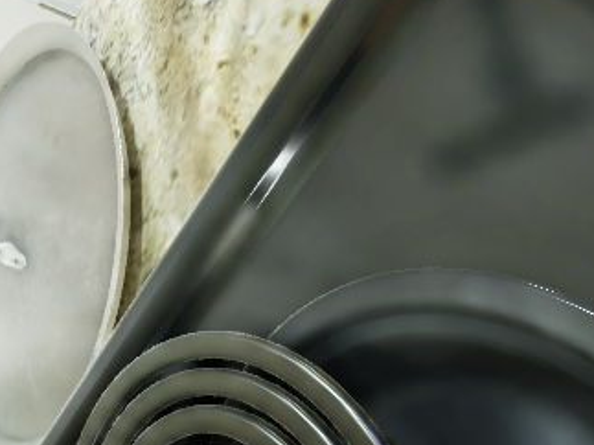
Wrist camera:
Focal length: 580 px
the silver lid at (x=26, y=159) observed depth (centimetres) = 42
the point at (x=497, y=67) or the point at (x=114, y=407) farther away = point at (x=114, y=407)
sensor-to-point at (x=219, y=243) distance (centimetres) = 19
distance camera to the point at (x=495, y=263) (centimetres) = 13
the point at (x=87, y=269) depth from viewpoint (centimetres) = 36
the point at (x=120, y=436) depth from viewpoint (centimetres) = 20
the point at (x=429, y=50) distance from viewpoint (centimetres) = 15
